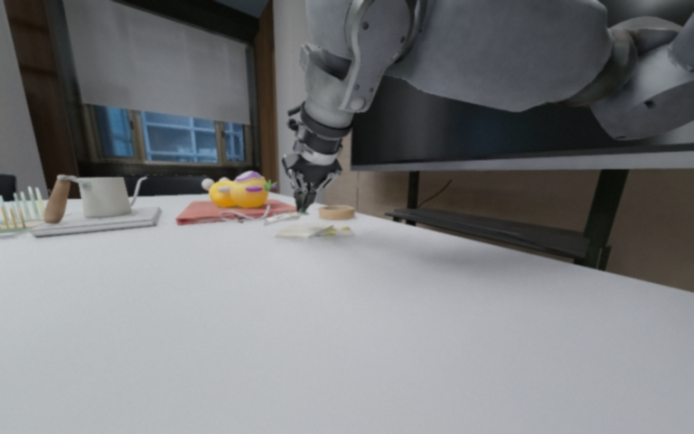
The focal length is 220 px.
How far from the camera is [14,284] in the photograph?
0.242 m

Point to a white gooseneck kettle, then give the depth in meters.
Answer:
[96, 203], 0.491 meters

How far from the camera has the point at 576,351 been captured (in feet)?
0.527

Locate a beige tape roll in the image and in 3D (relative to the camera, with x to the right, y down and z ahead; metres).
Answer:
[324,211], at (-0.058, -0.015, 0.584)

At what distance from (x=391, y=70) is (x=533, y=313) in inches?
10.77

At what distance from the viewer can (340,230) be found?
1.509 feet

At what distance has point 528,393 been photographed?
0.423 ft

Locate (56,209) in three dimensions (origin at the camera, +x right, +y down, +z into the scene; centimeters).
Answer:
(-56.3, -1.5, 43.5)

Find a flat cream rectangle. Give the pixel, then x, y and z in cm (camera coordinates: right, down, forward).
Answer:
(297, 231), at (-9.1, 2.8, 41.5)

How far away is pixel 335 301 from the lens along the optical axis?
0.218 meters

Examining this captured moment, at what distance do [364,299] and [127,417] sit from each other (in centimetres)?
16.9

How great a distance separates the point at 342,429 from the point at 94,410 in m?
0.129

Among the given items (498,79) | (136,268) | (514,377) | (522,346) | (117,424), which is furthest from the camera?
(136,268)

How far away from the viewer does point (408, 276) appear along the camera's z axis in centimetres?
27.4

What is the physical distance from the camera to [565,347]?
0.164 metres

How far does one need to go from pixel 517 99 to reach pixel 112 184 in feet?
2.501

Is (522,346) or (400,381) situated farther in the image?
(522,346)

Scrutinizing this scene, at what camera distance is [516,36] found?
7.89 inches

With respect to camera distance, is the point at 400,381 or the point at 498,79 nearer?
the point at 400,381

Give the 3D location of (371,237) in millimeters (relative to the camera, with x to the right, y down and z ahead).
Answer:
(48, 40, 437)
